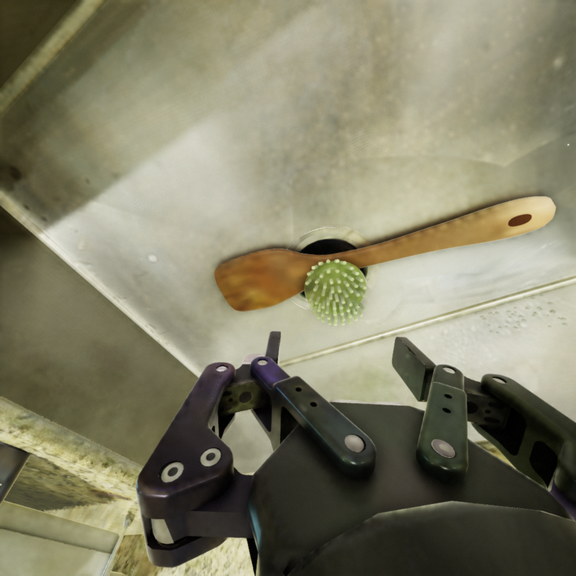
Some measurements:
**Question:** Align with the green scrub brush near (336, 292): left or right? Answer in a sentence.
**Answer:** Relative to the gripper, the green scrub brush near (336, 292) is on the right.

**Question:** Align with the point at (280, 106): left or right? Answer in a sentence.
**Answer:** Relative to the gripper, the point at (280, 106) is on the left.

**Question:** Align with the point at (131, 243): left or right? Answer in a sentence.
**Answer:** Relative to the gripper, the point at (131, 243) is on the left.

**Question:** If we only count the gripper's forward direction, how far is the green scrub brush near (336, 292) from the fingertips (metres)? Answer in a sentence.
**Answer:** Looking down the gripper's axis, the fingertips are behind the green scrub brush near (336, 292) by 0.093 metres.

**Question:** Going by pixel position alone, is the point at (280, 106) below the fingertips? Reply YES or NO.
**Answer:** NO.

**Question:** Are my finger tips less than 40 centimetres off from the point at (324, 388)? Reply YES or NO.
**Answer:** YES

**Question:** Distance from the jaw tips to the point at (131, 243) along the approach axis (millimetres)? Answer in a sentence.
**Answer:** The point at (131, 243) lies ahead of the gripper tips, along the gripper axis, by 103 millimetres.

